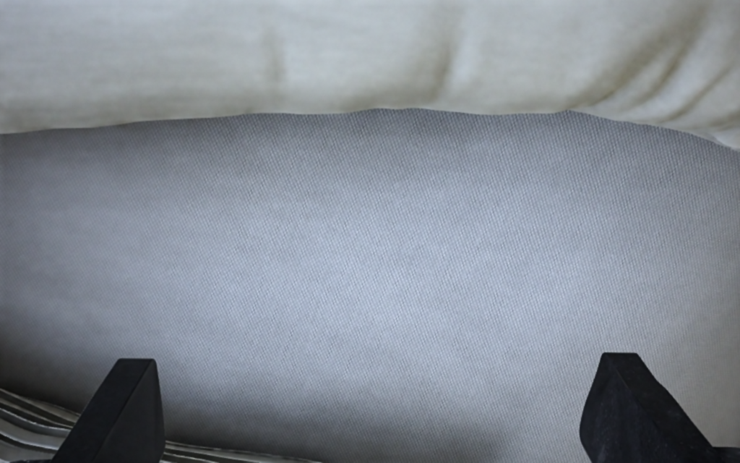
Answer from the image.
| jaw alignment to point (272,6) | 0.03 meters left, then 0.07 meters up. |
| required end effector move to reach point (446,65) | 0.02 meters right, then 0.05 meters up, then 0.09 meters forward. |
| point (631,64) left or right of hand | Right. |
